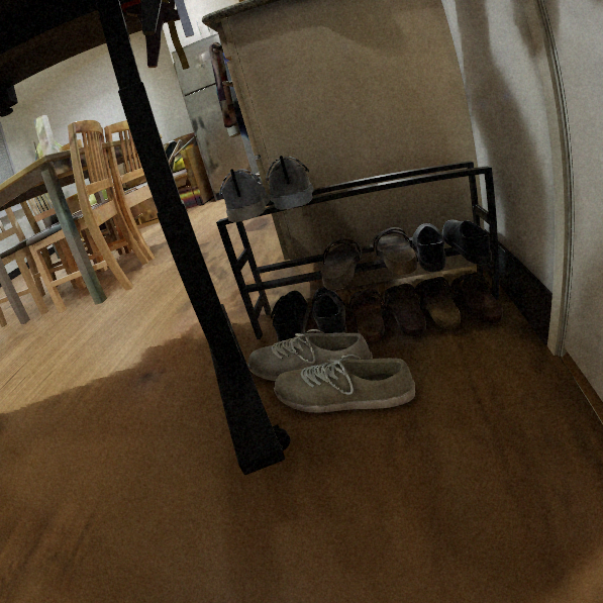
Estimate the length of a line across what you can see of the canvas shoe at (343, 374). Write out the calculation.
True span ≈ 9.9 cm
Edge pixels: (342, 355), (345, 409)
Span in the image = √((345 - 342)² + (409 - 355)²) = 54 px
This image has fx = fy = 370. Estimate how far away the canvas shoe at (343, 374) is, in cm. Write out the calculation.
Depth = focal length × true span / span in the image = 370 × 9.9 / 54 = 67.8 cm
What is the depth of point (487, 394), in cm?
57.1
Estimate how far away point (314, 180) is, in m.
0.958
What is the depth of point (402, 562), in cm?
36.6
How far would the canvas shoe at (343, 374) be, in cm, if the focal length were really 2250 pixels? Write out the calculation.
Depth = focal length × true span / span in the image = 2250 × 9.9 / 54 = 412.5 cm
